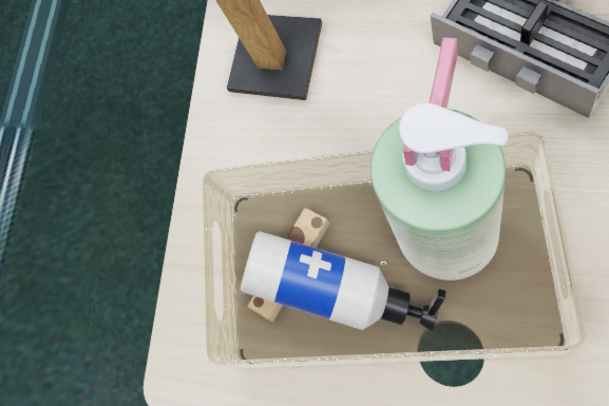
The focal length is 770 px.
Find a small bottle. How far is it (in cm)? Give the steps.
Position in the image: (343, 297)
Edge pixels: (248, 260), (436, 319)
Size in the image = sqrt((436 - 248)^2 + (319 - 260)^2) = 197 px
Actual size ≈ 14.9 cm
Distance = focal length * actual size / size in the image = 770 * 14.9 / 197 = 58.2 cm
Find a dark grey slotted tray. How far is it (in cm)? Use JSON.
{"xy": [541, 20], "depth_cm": 62.7}
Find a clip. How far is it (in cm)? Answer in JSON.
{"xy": [449, 43], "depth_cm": 44.1}
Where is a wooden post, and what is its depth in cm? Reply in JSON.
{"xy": [279, 45], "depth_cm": 70.0}
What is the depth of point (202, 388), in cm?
64.8
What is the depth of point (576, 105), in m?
0.616
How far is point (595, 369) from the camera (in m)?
0.560
